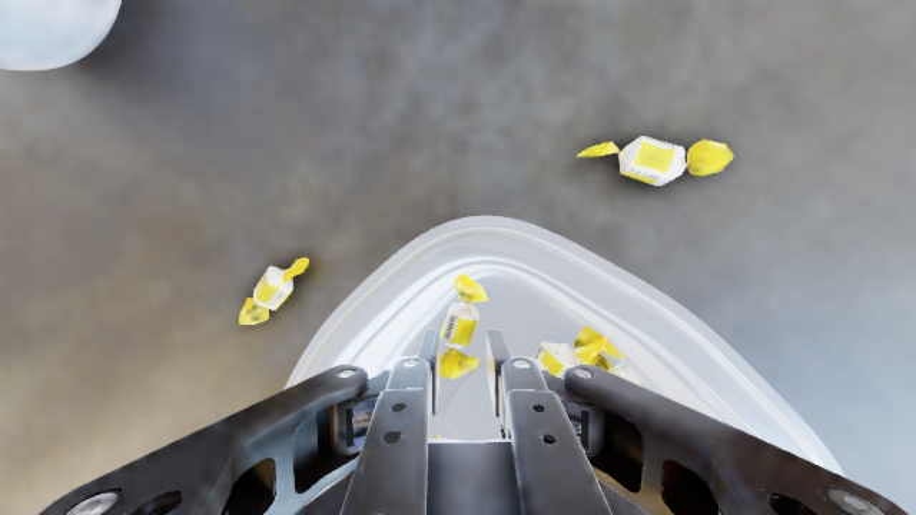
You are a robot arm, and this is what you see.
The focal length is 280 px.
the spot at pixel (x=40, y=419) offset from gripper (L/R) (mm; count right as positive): -315
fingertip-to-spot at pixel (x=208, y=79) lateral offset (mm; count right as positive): -152
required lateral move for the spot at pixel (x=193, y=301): left
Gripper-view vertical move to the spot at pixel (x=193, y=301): up
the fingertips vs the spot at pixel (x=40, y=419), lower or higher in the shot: higher
